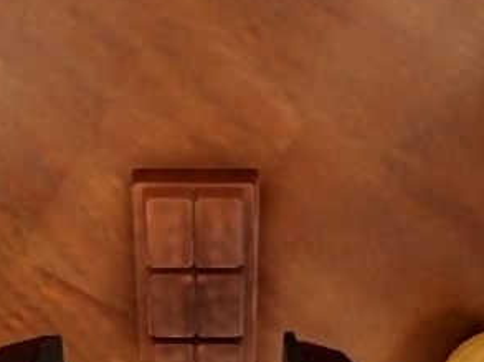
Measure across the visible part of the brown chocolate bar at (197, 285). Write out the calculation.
True size ≈ 3.1 cm
Endpoints: (137, 285), (257, 285)
Size in pixels = 257 − 137 = 120 px
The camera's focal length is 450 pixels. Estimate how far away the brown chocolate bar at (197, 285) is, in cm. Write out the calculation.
Depth = focal length × true size / size in pixels = 450 × 3.1 / 120 = 11.6 cm
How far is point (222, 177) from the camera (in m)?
0.111
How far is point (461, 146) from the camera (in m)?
0.114
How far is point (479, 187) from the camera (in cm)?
11.7
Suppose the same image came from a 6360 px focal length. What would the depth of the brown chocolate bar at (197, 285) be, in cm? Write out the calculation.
Depth = focal length × true size / size in pixels = 6360 × 3.1 / 120 = 164.3 cm
